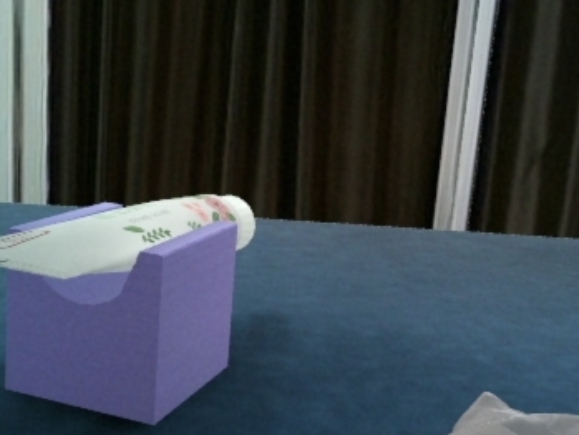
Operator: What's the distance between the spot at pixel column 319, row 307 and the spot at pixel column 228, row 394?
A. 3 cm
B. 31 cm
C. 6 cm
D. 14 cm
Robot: D
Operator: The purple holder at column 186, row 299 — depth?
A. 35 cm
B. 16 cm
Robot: A
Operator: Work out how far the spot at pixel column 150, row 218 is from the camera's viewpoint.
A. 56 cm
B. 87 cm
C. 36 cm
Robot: C
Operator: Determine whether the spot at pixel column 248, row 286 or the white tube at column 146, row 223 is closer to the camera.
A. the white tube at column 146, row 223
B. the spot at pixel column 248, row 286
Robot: A
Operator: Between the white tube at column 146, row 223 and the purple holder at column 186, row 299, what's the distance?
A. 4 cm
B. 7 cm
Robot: A
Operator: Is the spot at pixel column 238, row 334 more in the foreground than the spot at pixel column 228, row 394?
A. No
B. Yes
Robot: A
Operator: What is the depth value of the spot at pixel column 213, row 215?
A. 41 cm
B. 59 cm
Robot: A
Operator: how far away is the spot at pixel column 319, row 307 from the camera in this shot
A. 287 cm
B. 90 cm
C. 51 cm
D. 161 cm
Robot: C
